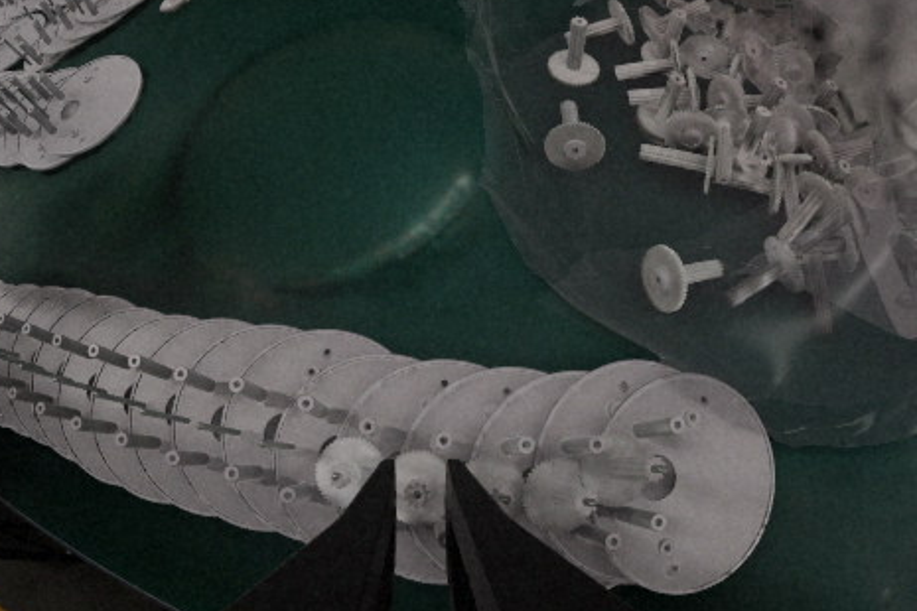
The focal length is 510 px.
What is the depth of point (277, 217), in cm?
17.8
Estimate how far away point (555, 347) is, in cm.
15.4
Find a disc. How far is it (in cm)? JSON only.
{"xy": [342, 379], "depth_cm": 15.3}
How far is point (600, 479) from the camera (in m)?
0.130
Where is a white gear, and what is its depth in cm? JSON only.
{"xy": [578, 148], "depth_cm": 15.3}
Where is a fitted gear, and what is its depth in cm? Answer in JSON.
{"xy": [559, 493], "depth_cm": 12.5}
